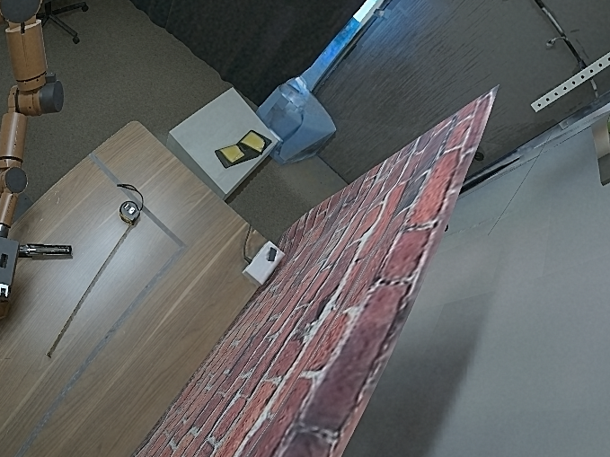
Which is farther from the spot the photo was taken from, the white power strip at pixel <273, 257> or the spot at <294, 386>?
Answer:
the white power strip at pixel <273, 257>
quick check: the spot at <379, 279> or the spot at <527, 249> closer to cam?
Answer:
the spot at <379, 279>
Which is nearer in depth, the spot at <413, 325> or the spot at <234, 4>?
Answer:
the spot at <413, 325>
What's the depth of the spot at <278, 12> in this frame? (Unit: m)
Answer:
1.86 m
